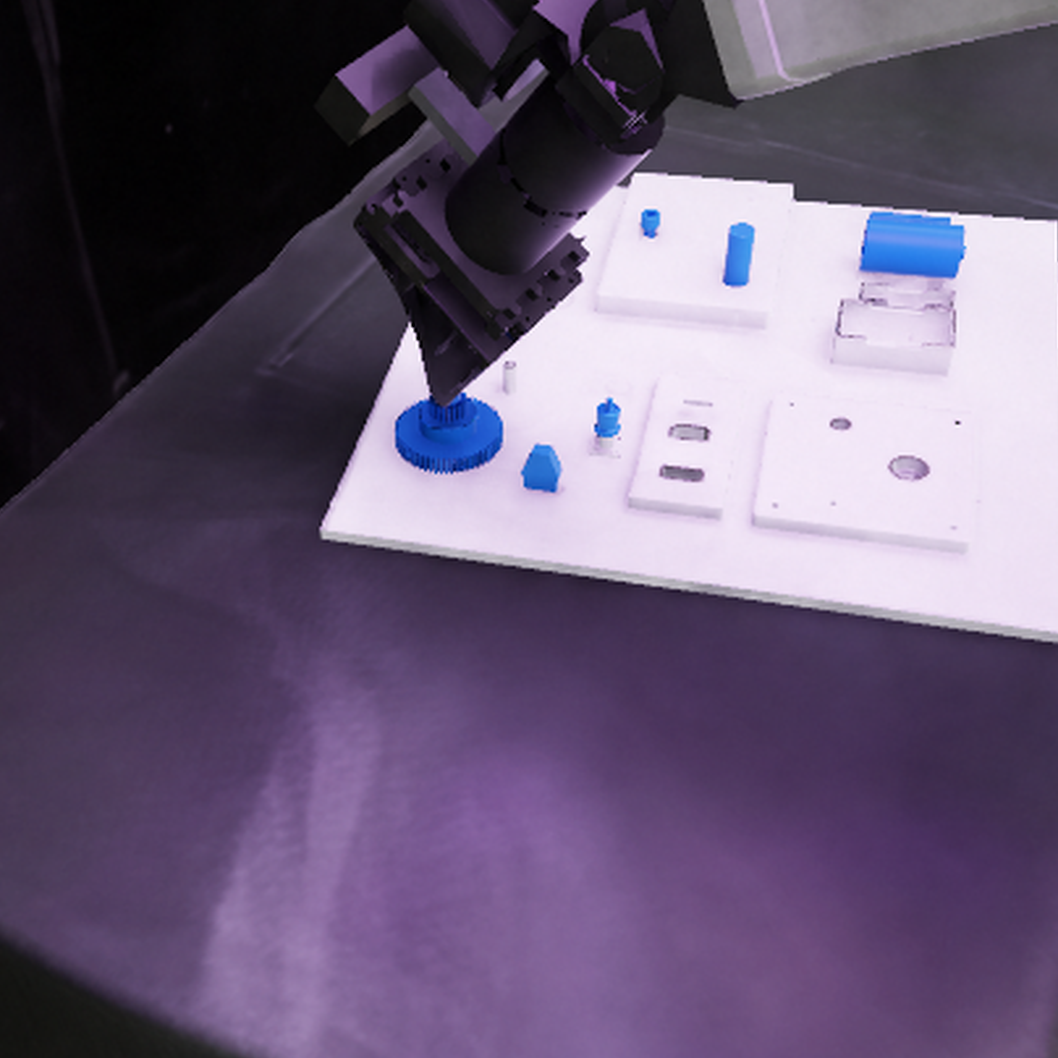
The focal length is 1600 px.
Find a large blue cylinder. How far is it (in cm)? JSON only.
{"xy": [938, 257], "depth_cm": 98.0}
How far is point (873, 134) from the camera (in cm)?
114.1
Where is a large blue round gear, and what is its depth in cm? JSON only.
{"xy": [467, 446], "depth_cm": 90.5}
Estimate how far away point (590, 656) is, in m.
0.808
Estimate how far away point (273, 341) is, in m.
1.015
